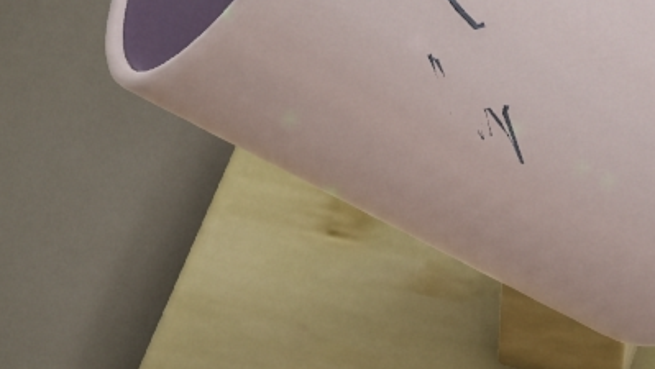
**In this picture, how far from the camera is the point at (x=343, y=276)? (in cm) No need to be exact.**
61

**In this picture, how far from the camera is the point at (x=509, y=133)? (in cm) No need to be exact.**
42

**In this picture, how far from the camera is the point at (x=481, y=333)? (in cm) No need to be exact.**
60

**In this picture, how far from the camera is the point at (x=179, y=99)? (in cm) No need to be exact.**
43

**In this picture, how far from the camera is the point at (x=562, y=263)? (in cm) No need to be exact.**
44

